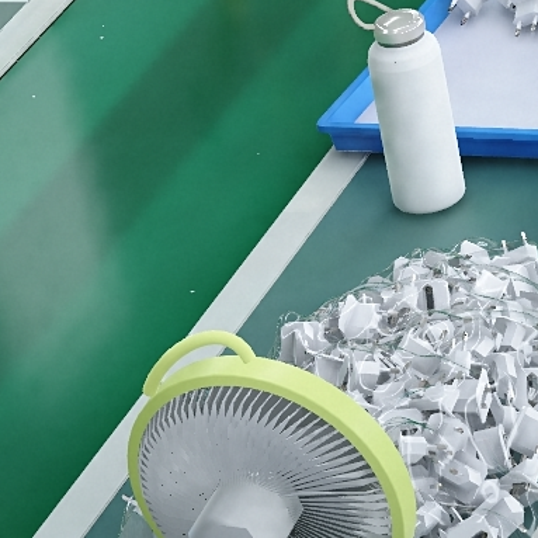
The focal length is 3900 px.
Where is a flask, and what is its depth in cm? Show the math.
Pixel: (409, 152)
Edge pixels: (380, 130), (452, 117)
Size in pixels = √((452 − 380)² + (130 − 117)²) = 73 px
True size ≈ 6.2 cm
Distance = focal length × true size ÷ size in pixels = 3900 × 6.2 ÷ 73 = 331.2 cm
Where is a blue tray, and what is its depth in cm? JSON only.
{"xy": [476, 141], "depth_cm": 343.0}
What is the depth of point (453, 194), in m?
3.362
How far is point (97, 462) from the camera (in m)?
3.082
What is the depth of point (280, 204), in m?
3.445
